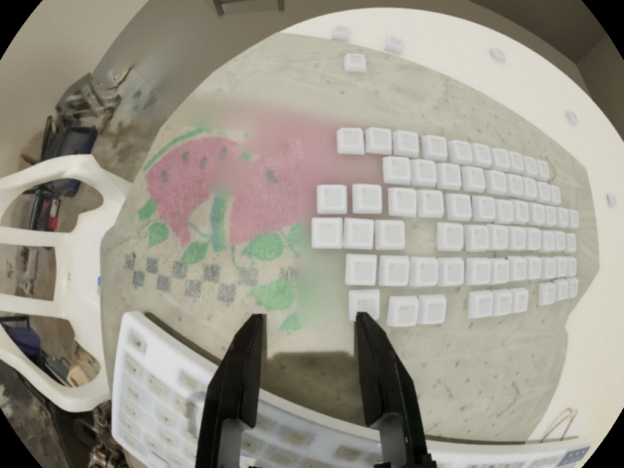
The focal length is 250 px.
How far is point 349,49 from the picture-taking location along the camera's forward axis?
0.503 ft

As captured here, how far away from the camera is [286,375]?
116 mm

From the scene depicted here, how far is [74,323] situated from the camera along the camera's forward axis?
1.524ft

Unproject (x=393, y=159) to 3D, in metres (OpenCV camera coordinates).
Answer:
(0.045, -0.041, 0.127)

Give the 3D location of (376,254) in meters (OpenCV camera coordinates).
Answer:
(0.034, 0.011, 0.126)

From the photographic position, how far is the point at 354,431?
0.092 meters

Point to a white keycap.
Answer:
(370, 301)

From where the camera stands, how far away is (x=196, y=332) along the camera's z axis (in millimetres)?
121

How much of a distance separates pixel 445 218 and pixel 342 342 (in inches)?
3.54

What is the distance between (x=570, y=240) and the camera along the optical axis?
0.377 ft

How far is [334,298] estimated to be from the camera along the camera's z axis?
123 millimetres

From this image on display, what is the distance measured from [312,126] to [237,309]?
115mm

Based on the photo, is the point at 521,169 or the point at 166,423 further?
the point at 521,169

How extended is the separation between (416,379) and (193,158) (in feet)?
0.619

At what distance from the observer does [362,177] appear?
13.3cm

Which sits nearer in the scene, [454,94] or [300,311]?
[300,311]

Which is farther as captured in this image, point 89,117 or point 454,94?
point 89,117

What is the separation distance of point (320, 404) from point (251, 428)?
0.157 feet
